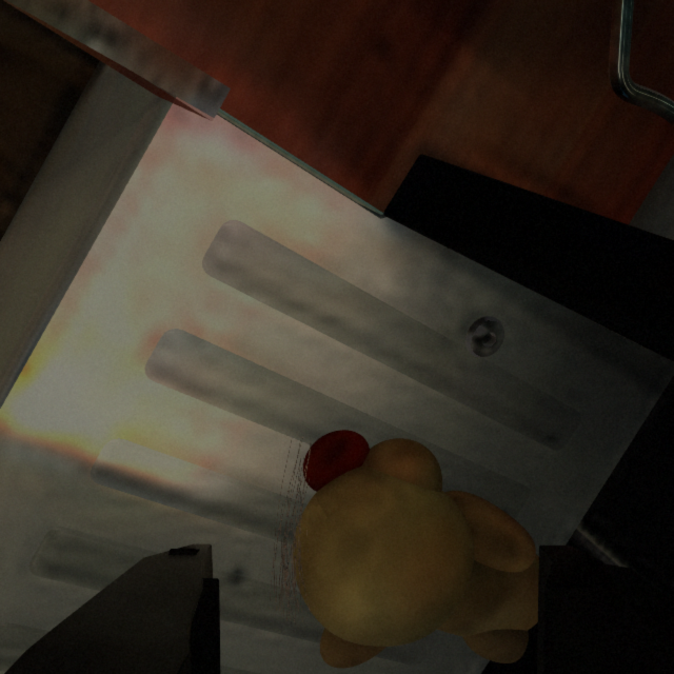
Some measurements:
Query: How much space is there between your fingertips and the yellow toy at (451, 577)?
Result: Around 16 millimeters.
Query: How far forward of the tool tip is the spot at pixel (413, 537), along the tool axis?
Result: Around 6 millimeters.
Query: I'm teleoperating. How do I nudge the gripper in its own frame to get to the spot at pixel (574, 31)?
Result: Right by 33 millimeters / up by 91 millimeters / forward by 18 millimeters.
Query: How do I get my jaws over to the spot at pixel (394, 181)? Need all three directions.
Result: Right by 4 millimeters / up by 66 millimeters / forward by 14 millimeters.
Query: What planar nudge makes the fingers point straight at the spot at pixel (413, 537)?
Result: Right by 6 millimeters / up by 13 millimeters.
